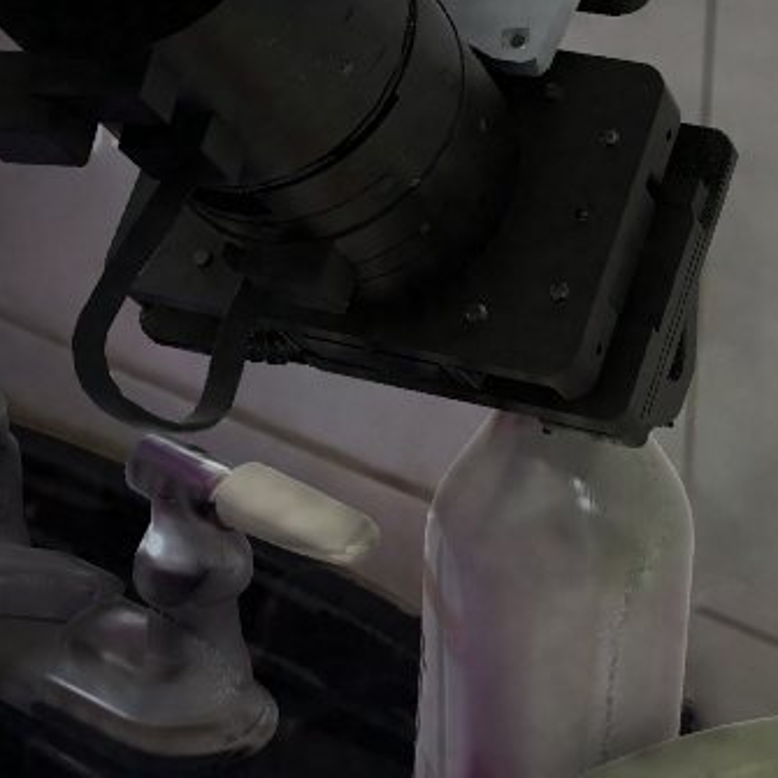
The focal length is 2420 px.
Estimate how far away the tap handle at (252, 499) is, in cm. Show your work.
Physical size ≈ 1.9 cm
Edge pixels: (242, 531), (264, 465)
Size in the image = √((264 - 242)² + (531 - 465)²) = 70 px
Distance from the camera = focal length × physical size / size in the image = 2420 × 1.9 / 70 = 65.7 cm
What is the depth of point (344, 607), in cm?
72.6
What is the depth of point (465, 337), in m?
0.449
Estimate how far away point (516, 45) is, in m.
0.465
